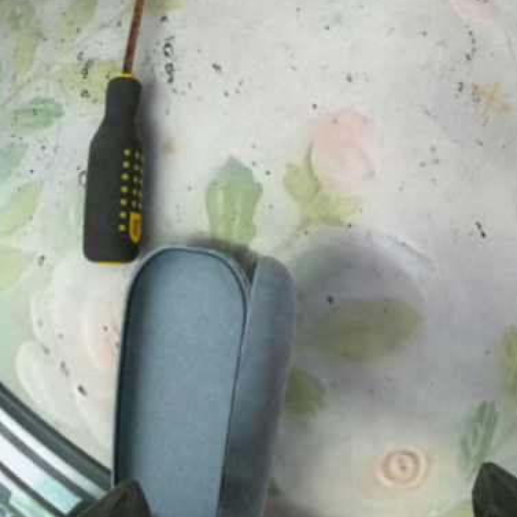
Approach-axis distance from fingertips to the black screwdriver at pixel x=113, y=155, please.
107 mm along the approach axis.
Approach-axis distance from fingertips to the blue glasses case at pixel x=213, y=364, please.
95 mm along the approach axis.
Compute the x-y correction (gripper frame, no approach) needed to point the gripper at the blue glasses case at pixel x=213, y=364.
You'd move 42 mm to the left and 21 mm down.
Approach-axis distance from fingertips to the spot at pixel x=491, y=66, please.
150 mm along the approach axis.
